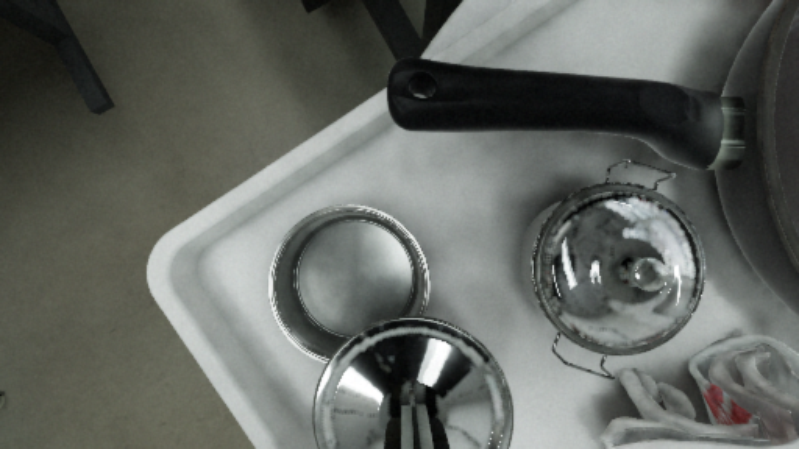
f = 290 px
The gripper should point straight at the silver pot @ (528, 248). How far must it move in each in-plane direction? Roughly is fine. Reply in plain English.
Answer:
Needs 0.08 metres to the right and 0.08 metres up to point at the silver pot @ (528, 248).
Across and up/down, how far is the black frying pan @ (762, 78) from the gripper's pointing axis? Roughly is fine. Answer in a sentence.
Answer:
To center the black frying pan @ (762, 78) on the tool axis, the gripper moves 0.18 metres to the right and 0.17 metres up.
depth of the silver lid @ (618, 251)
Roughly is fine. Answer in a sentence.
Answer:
I'd estimate 0.16 metres.
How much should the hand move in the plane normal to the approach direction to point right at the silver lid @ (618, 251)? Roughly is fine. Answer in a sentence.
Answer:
The alignment correction needed for the silver lid @ (618, 251) in the end effector's frame is 0.11 metres to the right and 0.08 metres up.
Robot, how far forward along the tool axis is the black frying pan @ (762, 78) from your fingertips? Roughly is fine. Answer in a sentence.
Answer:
I'd say 0.01 metres.
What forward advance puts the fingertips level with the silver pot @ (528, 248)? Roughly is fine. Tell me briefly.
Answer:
About 0.05 metres along the axis.
